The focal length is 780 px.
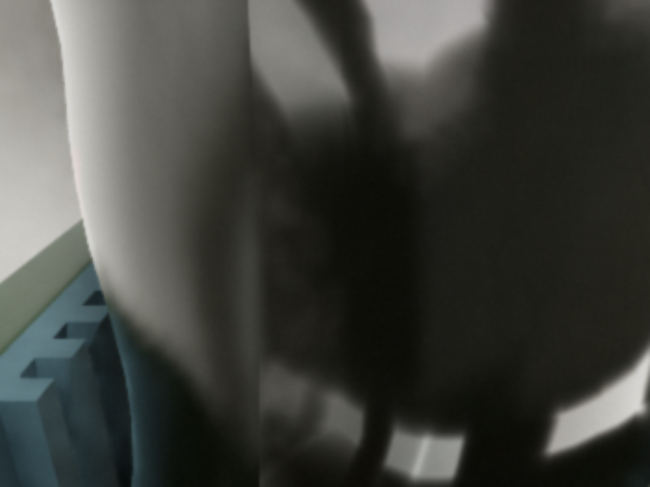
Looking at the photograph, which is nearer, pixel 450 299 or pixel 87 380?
pixel 450 299

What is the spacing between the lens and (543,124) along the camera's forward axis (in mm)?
26

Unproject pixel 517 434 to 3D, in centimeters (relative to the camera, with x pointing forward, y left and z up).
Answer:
(2.6, -0.7, -0.7)

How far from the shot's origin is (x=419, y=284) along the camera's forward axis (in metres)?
0.025

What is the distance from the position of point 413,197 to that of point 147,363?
0.014 m

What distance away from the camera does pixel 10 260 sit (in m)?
0.138

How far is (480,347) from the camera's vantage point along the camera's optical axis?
2.6cm

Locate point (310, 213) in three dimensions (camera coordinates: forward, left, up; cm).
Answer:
(2.6, 0.0, 0.1)

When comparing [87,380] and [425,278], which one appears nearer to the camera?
[425,278]

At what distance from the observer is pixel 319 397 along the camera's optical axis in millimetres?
26

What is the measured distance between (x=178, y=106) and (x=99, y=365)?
24 millimetres

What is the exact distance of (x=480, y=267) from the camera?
26 mm

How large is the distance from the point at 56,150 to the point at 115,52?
11.2 cm

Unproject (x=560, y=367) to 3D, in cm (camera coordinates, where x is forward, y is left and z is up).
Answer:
(2.7, -0.8, -0.4)

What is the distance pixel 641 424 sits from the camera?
30 millimetres

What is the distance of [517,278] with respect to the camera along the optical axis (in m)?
0.026

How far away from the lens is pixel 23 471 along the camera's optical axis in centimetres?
4.2
